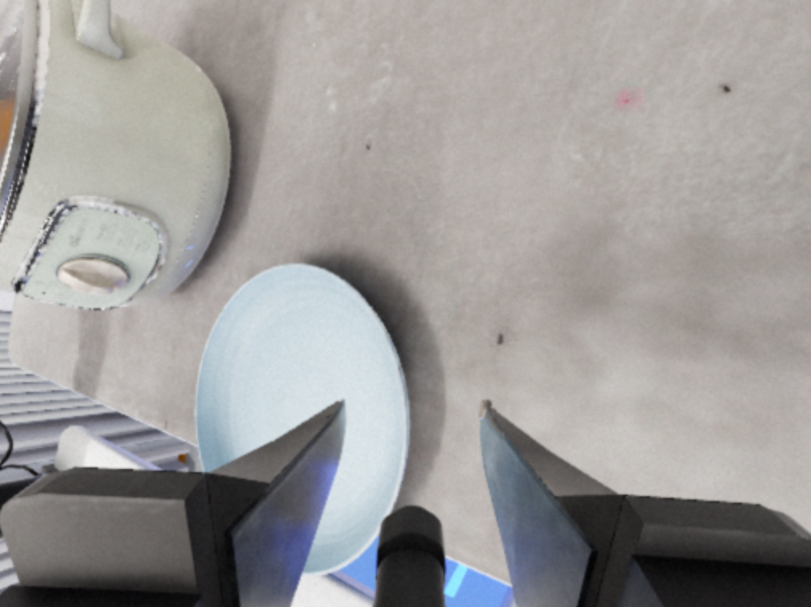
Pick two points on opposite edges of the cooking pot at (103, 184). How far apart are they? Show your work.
Real span ≈ 22.0 cm
Edges: (77, 308), (137, 26)
Apparent span = √((137 - 77)² + (308 - 26)²) = 288 px
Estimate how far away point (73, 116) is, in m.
0.223
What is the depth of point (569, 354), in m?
0.179
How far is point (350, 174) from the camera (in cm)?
26.1
